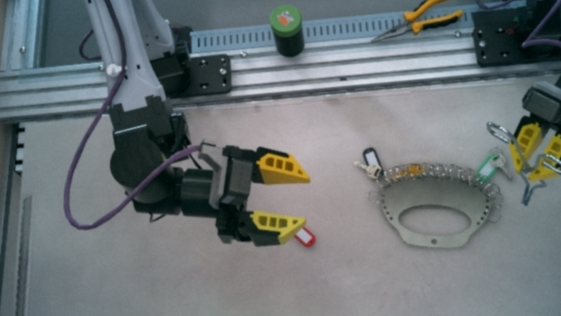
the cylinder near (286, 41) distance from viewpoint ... 48.4 in.
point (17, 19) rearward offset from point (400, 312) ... 10.5 in.
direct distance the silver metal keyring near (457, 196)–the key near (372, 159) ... 5.7 in.
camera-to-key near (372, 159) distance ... 47.1 in.
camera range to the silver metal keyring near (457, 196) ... 45.5 in.
